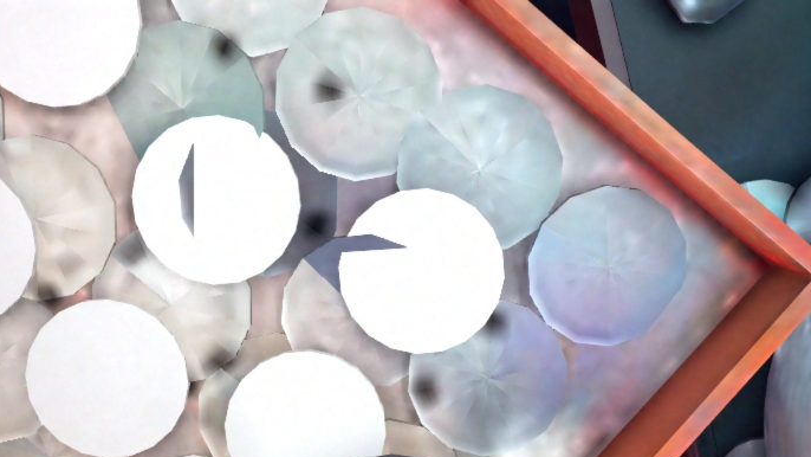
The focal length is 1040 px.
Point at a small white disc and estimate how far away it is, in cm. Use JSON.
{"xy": [131, 365], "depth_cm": 16.9}
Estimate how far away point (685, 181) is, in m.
0.161
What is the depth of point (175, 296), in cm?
16.8
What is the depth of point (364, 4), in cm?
16.1
